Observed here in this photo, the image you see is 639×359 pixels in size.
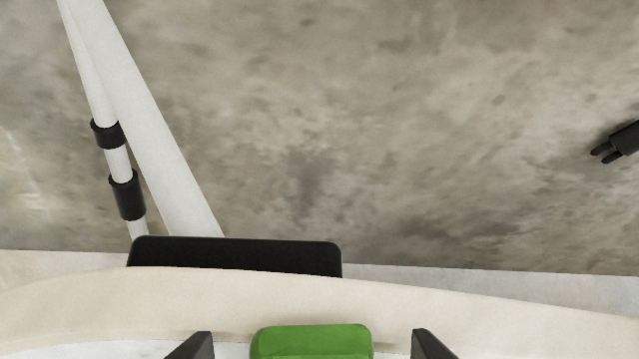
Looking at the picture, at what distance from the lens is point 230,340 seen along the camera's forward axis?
0.116 m

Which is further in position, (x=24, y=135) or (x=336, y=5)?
(x=24, y=135)

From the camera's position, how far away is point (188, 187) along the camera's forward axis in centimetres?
18.8

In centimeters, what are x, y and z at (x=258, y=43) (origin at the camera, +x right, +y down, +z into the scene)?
(-3.8, -8.5, 35.8)

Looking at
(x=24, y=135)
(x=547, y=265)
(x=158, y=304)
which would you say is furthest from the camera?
(x=547, y=265)

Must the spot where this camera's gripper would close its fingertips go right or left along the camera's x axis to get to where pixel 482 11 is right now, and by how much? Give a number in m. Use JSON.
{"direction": "right", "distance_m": 0.099}

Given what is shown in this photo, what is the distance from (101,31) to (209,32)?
4.82 inches

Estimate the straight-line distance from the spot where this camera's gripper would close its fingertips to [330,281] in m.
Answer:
0.016

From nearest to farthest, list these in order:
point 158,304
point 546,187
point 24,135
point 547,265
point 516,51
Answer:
1. point 158,304
2. point 516,51
3. point 24,135
4. point 546,187
5. point 547,265

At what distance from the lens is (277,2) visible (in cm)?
33.5

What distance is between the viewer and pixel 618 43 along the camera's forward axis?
36.1 centimetres

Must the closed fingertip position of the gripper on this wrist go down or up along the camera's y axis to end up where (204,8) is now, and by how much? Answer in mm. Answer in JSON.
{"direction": "up", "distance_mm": 137}

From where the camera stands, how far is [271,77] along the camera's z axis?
379 mm

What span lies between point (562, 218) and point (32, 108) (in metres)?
0.439

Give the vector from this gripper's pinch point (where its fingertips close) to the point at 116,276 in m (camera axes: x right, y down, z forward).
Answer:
(-0.041, -0.015, 0.004)

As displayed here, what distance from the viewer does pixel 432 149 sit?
435 mm

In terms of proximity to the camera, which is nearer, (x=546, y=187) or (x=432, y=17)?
(x=432, y=17)

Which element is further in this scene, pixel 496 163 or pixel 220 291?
pixel 496 163

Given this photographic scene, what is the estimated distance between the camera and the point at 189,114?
1.327ft

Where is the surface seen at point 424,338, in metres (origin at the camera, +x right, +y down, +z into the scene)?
(0.019, 0.029, 0.105)

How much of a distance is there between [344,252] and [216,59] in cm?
25.1

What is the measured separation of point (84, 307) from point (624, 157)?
17.22 inches

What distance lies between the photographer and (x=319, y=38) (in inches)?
13.99

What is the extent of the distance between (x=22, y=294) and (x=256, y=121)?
296 millimetres

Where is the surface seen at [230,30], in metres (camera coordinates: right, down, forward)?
(-0.055, -0.092, 0.350)

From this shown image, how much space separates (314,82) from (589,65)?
0.181 m

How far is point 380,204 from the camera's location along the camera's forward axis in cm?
49.0
